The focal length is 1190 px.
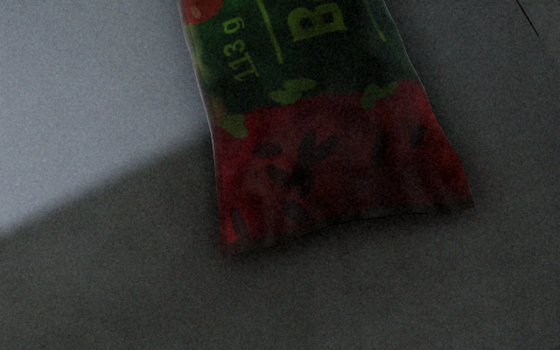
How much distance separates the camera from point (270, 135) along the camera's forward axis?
1.045 feet

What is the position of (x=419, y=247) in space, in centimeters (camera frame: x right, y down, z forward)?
(3.8, 2.0, 32.6)

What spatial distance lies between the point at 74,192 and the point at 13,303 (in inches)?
1.42

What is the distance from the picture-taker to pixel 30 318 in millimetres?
318

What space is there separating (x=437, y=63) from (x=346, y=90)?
42mm

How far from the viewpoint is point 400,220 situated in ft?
1.083

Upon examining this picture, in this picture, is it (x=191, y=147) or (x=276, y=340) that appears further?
(x=191, y=147)

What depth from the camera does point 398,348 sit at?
1.024ft

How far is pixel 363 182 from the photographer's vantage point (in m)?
0.321

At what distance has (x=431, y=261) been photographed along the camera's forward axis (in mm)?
324

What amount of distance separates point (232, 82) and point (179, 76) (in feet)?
0.110

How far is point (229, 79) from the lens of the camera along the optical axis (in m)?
0.325

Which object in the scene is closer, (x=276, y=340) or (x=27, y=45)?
(x=276, y=340)

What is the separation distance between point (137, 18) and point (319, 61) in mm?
68

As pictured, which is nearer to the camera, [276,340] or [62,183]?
[276,340]

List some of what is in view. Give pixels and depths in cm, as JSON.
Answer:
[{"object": "green food packet", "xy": [303, 76], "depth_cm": 32.6}]

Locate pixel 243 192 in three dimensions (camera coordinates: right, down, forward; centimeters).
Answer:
(-1.0, 0.5, 31.6)

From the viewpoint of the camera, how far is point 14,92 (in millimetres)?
352
